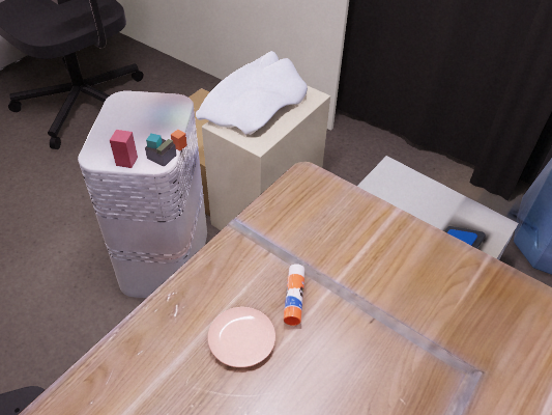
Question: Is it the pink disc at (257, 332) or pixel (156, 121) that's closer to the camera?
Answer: the pink disc at (257, 332)

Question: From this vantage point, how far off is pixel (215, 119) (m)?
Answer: 1.730 m

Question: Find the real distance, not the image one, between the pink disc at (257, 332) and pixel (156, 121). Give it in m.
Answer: 0.936 m

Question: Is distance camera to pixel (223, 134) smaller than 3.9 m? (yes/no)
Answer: yes

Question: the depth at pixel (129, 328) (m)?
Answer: 0.817 m

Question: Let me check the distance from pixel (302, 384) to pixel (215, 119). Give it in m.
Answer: 1.125 m

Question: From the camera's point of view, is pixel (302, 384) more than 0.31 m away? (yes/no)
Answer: yes

